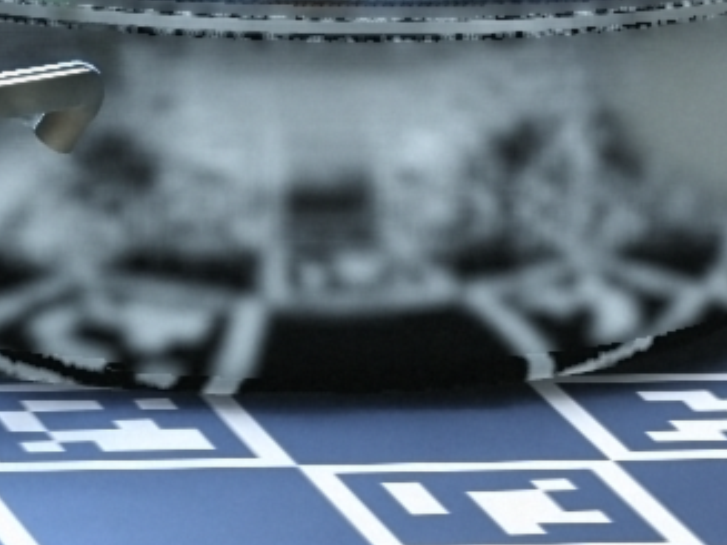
Estimate the camera's range to point (118, 434). Roughly is fine.
=> About 21 inches.
For this image, determine the depth of the steel pot at (234, 54). Roughly is fine.
=> About 21 inches.
What depth does the camera see point (694, 501) at? Roughly is fine.
=> About 21 inches.
Does point (672, 72) lie beyond 9.2 inches of the camera? Answer yes or no.
=> Yes.
Tell me how far it is between the steel pot at (234, 54) and point (118, 434). Roughly is fine.
=> About 1 inch.
Compute the depth of point (585, 303) in camera coordinates. Roughly is fine.
=> About 21 inches.
